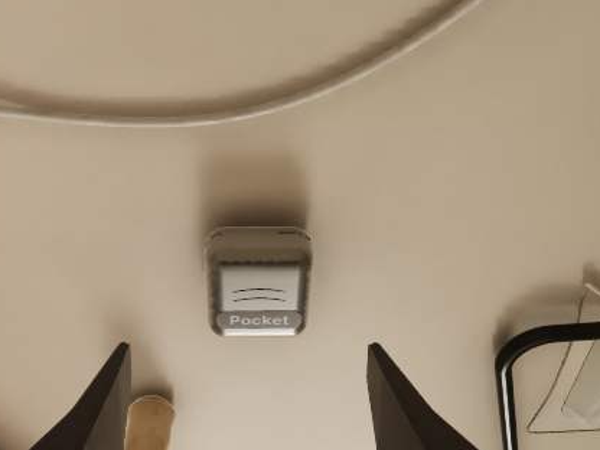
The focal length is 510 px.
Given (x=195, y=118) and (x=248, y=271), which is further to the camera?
(x=248, y=271)

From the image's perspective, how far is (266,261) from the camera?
184 millimetres

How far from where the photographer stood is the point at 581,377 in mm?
276

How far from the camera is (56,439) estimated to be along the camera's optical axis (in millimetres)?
106

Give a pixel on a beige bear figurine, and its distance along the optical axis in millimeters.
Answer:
[149,433], 242 millimeters

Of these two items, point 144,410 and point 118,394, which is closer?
point 118,394

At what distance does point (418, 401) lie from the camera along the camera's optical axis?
0.127 meters

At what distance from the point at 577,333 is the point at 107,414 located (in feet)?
0.648

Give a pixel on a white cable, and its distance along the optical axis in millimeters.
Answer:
[456, 13], 151 millimeters

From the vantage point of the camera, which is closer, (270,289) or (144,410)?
(270,289)

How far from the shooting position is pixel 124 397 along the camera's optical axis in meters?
0.137

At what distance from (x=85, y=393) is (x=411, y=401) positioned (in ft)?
0.245

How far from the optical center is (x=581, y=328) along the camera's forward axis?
23.9cm

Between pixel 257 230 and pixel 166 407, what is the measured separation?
115mm

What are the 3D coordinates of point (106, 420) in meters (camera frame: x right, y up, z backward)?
(-0.045, -0.044, -0.120)

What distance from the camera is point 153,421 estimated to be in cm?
24.5

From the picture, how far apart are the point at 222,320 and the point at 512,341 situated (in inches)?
5.06

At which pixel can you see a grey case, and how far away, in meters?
(254, 294), 0.192 meters

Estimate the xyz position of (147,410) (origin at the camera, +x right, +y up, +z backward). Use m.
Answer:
(-0.073, -0.086, -0.248)

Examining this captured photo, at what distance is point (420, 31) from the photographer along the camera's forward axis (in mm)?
155
